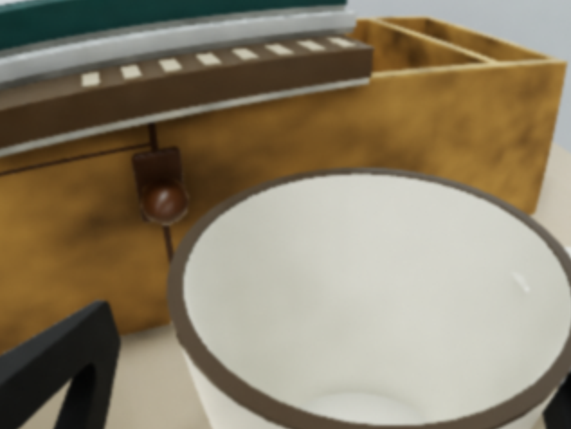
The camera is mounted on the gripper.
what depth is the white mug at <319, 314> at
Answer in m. Roughly 0.140 m.
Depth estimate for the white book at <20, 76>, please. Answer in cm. Roughly 13.1 cm.
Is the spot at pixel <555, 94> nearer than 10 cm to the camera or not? No.
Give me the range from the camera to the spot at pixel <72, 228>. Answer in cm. Roughly 15.9 cm.
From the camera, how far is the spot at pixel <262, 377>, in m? Roughly 0.136 m.
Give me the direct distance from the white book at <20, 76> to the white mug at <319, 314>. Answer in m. Roughly 0.111 m.
